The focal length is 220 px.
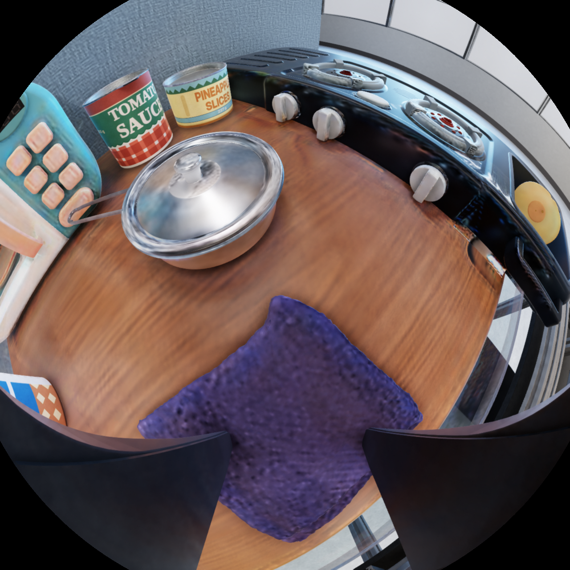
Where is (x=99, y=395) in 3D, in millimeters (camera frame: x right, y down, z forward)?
(-118, 70, 95)

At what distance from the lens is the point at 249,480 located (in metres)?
0.075

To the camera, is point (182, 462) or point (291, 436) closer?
point (182, 462)

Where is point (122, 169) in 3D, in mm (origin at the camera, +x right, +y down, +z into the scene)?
(-164, -116, 162)

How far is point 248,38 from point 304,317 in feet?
1.310

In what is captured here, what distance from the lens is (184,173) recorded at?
0.096 m

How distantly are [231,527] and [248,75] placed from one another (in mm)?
368

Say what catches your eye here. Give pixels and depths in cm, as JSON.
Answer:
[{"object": "silver pot lid", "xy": [158, 217], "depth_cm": 10.2}, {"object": "yellow pineapple can", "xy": [197, 98], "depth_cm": 14.7}, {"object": "silver metal pan", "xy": [234, 250], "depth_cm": 11.2}, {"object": "stove knob", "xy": [324, 128], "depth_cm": 14.7}]

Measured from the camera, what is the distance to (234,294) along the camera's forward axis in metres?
0.118

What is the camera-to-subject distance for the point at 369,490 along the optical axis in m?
0.079

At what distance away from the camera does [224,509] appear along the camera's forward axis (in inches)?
2.97

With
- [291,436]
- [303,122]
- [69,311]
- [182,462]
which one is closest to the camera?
[182,462]

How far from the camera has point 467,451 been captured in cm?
2.6

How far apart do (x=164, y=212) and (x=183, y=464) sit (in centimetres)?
11.2

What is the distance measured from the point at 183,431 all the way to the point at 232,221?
0.105 meters

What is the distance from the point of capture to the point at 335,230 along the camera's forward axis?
132 millimetres

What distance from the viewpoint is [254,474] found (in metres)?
0.077

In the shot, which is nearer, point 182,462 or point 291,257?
point 182,462
